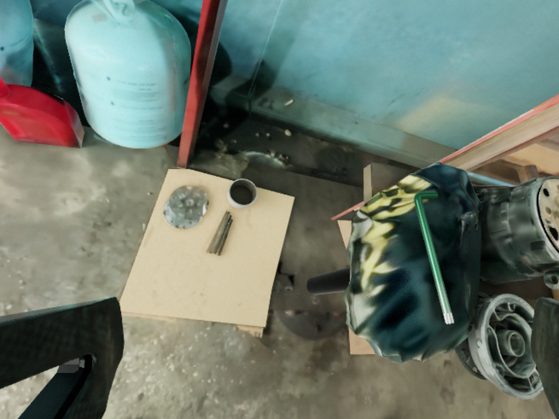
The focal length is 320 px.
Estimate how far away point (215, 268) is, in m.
0.823
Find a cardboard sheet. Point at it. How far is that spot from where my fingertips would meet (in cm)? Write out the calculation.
Where the fingertips would meet: at (323, 327), depth ≈ 7.1 cm
Cardboard sheet: at (249, 268), depth ≈ 85.7 cm
Ahead = object depth - fingertip depth = 85.7 - 7.1 = 78.6 cm
Right of the fingertips ≈ -18.8 cm
Down from the fingertips ≈ 19.0 cm
Straight-line distance = sqrt(ahead^2 + right^2 + down^2) = sqrt(78.6^2 + (-18.8)^2 + 19.0^2) = 83.0 cm
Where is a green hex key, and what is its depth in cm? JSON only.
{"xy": [432, 258], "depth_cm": 32.7}
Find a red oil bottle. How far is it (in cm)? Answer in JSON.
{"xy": [50, 114], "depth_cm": 65.2}
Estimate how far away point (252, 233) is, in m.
0.891
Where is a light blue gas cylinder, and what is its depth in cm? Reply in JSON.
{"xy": [118, 67], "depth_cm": 60.9}
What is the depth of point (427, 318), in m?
0.322
